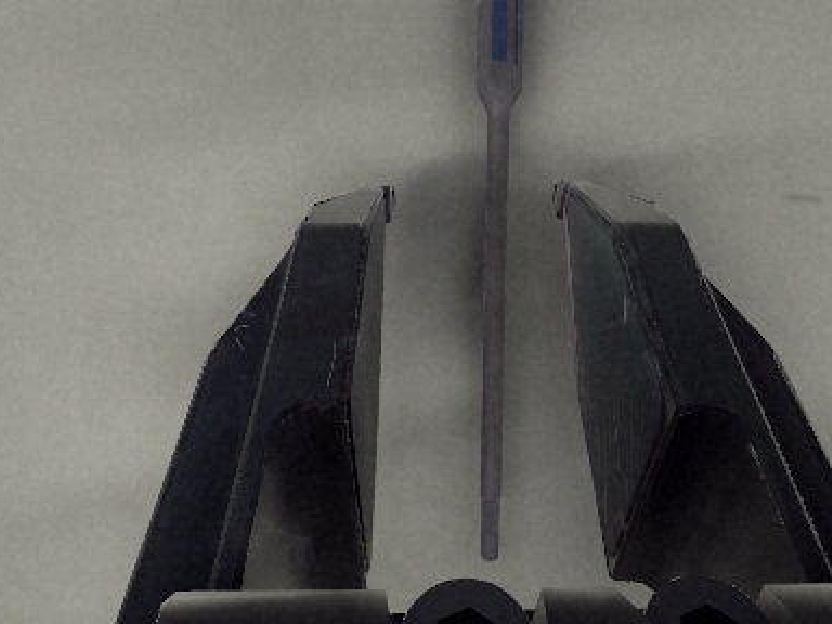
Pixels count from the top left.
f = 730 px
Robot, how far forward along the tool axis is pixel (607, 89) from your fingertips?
19 mm from the fingertips.
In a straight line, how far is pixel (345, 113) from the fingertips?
Roughly 26 mm.
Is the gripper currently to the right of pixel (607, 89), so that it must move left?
No
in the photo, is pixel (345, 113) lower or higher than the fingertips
Pixel (345, 113) is higher in the photo.
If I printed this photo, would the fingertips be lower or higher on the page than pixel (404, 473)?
In the photo, the fingertips appear higher than pixel (404, 473).
